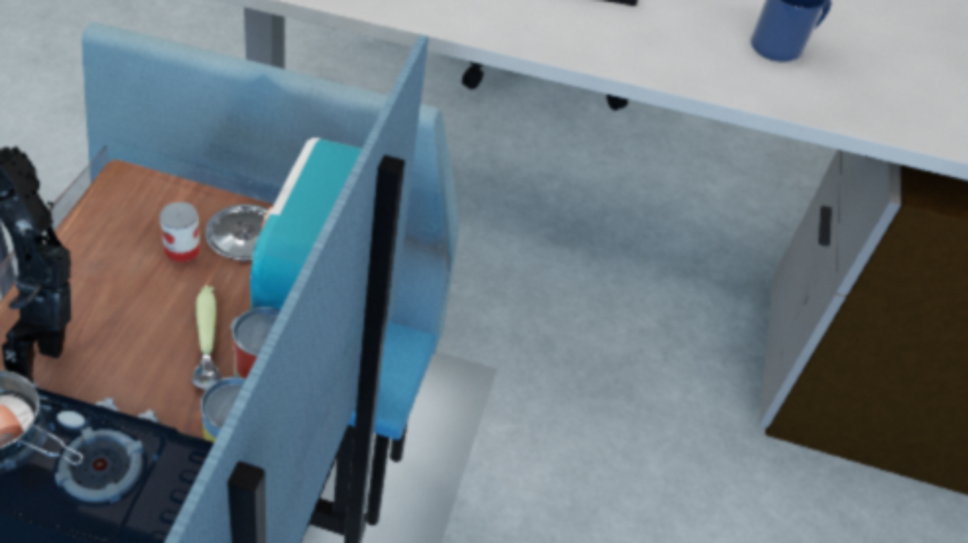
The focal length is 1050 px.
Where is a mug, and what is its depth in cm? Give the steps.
Location: (782, 26)
Edges: (761, 10), (814, 31)
Size in the image = sqrt((814 - 761)**2 + (31 - 10)**2) = 57 px
Real size ~ 8.0 cm
Distance = focal length * real size / size in the image = 1050 * 8.0 / 57 = 147.4 cm
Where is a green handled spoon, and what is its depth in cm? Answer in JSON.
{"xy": [205, 315], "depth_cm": 120.0}
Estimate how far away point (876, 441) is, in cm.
188.7
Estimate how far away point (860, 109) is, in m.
1.490
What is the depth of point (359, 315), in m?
1.134
